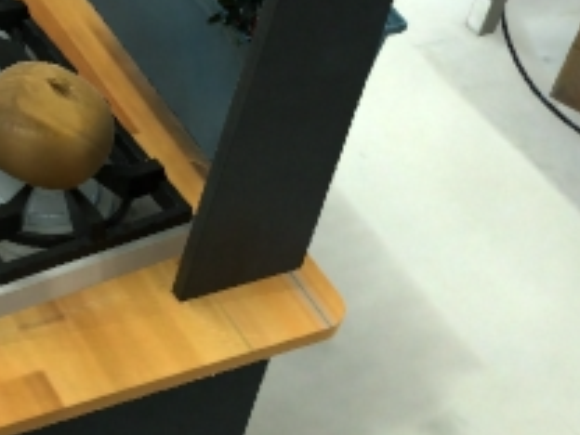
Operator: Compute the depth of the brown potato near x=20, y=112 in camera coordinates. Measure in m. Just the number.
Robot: 0.87
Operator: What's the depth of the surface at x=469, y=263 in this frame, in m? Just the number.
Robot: 1.88
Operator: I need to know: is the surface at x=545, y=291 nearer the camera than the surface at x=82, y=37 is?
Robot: No
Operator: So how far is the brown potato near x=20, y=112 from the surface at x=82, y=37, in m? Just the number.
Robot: 0.22
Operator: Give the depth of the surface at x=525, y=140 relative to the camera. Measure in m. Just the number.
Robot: 2.09
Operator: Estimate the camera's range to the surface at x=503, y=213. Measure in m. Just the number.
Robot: 1.97
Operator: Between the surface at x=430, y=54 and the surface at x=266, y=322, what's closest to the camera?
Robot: surface at x=266, y=322
